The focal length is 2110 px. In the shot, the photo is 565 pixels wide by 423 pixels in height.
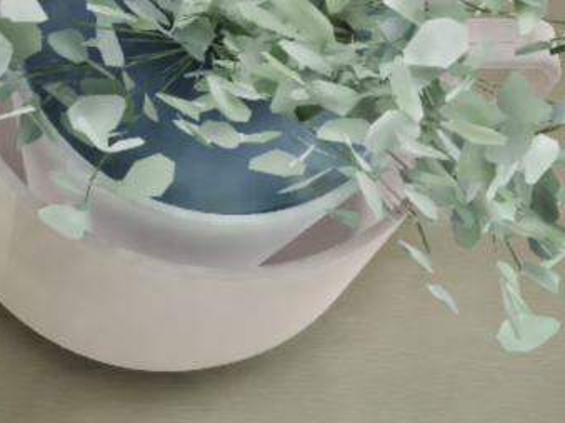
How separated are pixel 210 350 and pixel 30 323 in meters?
0.046

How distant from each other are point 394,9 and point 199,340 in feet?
0.528

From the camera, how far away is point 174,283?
473mm

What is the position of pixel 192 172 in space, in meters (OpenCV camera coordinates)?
(-0.021, -0.009, 0.481)

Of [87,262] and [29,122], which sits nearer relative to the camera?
[29,122]

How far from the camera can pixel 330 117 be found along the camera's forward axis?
49.4 centimetres

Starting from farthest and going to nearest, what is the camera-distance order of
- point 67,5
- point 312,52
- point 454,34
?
point 67,5
point 312,52
point 454,34

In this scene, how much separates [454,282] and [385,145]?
0.215 m

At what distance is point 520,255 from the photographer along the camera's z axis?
1.925ft

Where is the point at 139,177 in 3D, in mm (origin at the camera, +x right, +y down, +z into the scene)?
(-30, -7, 442)

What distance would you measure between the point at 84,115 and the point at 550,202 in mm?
95

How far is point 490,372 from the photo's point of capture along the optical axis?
1.872 feet

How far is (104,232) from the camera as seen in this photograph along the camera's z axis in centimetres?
50.3

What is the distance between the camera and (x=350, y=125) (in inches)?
16.08

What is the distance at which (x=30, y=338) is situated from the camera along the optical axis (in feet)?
1.791

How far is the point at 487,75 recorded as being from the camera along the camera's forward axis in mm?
608

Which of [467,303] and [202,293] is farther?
[467,303]

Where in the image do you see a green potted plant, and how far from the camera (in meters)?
[235,89], 0.435 meters
